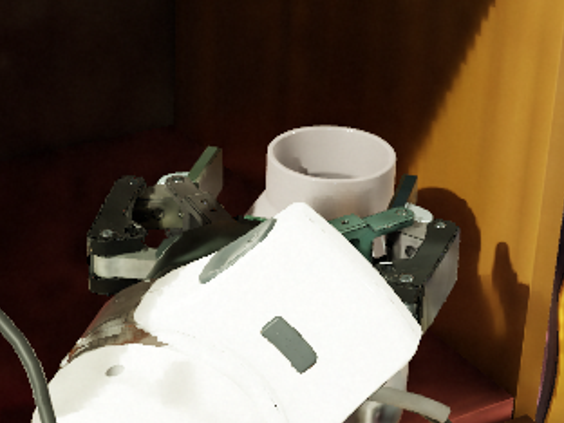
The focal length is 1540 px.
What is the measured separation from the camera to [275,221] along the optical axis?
51.2cm

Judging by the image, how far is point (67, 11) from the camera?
99.5cm

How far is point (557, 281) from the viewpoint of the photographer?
121.1 centimetres

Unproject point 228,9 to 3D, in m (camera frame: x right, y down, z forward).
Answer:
(-0.034, -0.128, 0.973)

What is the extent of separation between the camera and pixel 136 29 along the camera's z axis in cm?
102.9

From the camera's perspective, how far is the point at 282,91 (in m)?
0.936

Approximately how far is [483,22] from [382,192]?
4.36 inches

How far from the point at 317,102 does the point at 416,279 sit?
0.317 meters

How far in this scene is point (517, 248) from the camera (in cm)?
76.8

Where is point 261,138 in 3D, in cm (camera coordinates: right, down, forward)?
(-1.3, -4.6, 97.3)

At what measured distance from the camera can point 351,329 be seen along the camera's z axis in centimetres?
50.5

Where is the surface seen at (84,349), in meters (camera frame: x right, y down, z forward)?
(-0.066, 0.046, 0.514)

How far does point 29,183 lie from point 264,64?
173 mm

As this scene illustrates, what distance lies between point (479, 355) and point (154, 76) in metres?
0.347

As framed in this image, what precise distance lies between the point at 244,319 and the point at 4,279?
0.406 metres

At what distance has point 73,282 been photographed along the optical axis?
884 mm

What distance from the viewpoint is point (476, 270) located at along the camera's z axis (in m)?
0.803
